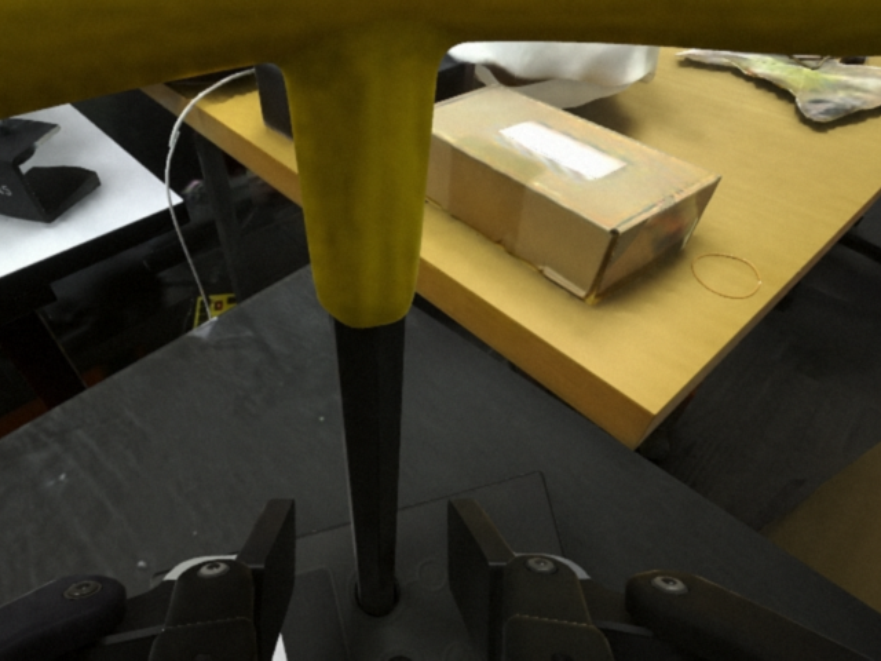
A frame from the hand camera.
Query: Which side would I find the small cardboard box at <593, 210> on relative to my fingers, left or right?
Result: Right.
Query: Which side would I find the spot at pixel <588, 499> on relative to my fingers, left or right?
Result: Right.
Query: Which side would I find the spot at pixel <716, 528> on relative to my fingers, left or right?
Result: Right.
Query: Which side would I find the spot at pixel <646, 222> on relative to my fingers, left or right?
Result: Right.
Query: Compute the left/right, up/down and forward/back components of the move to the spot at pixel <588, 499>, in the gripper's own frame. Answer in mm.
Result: Right by 92 millimeters, down by 20 millimeters, forward by 86 millimeters.
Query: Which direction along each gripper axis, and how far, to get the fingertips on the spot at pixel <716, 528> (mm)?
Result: Right by 140 millimeters, down by 29 millimeters, forward by 77 millimeters.
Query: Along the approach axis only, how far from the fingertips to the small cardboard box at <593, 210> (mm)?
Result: 116 millimeters.
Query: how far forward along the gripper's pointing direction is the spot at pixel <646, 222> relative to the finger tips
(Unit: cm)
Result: 11.4 centimeters.
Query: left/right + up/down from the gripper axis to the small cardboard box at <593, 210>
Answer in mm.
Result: Right by 107 millimeters, up by 108 millimeters.
